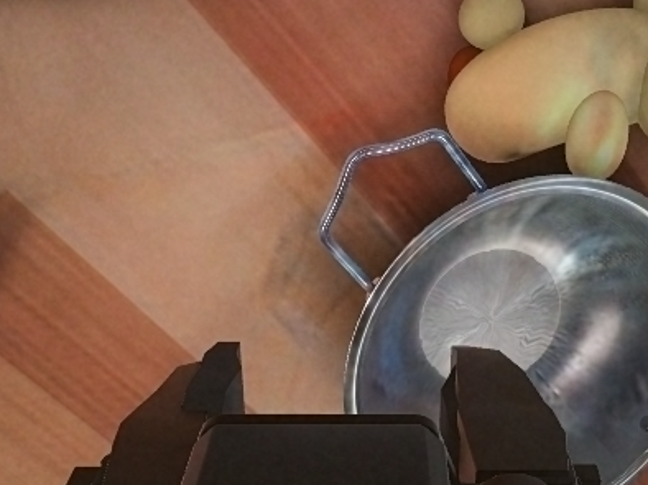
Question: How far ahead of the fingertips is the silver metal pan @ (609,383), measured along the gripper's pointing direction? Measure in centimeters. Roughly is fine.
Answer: 7 centimeters from the fingertips.

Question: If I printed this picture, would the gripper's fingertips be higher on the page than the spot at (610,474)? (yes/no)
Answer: Yes.

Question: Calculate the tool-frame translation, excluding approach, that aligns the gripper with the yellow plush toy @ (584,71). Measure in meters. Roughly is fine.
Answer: To line the gripper up with the yellow plush toy @ (584,71) in its own frame, it should move 0.05 meters to the right and 0.05 meters up.

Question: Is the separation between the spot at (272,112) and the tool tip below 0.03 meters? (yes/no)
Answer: no

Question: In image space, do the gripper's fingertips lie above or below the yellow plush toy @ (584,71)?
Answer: In the picture, the gripper's fingertips are below the yellow plush toy @ (584,71).

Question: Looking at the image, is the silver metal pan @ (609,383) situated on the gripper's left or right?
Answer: Right, that's it.

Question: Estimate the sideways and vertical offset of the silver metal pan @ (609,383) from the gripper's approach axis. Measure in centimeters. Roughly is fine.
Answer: It's 7 centimeters to the right and 4 centimeters down.

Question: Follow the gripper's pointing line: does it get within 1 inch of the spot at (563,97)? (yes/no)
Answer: no

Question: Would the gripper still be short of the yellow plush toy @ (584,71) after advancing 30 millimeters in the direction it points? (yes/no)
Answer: yes

